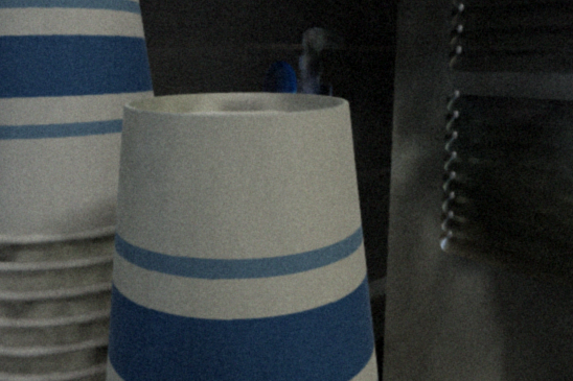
The remaining forward travel before the fingers are even with pixel <104, 43> is 0.118m.
The remaining forward travel before the fingers are even with pixel <366, 333> is 0.035m.
The end effector points straight at pixel <104, 43> after shifting 0.050m to the left and 0.034m up.
Measured against the claw, pixel <366, 333> lies right.
